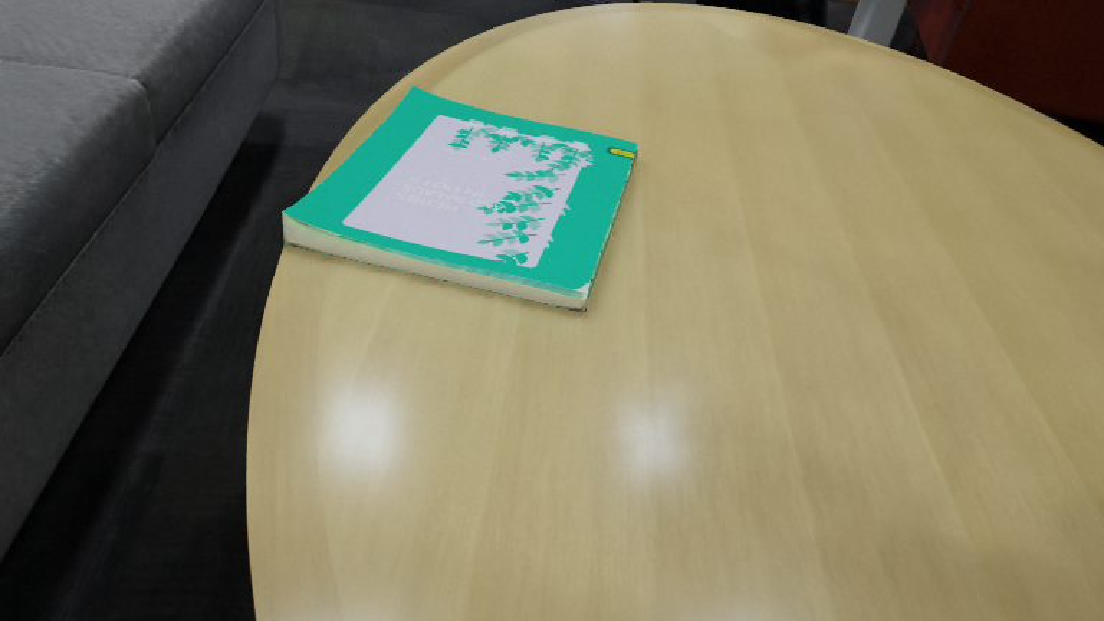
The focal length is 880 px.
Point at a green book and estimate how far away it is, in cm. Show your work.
Position in the image: (385, 212)
Opposite edges: (342, 163), (613, 231)
Apparent size = sqrt((613 - 342)^2 + (231 - 163)^2) = 279 px
Real size ≈ 19.3 cm
Depth = focal length * real size / apparent size = 880 * 19.3 / 279 = 60.9 cm
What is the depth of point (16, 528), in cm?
78.8
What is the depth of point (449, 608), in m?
0.342
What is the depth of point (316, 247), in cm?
53.4
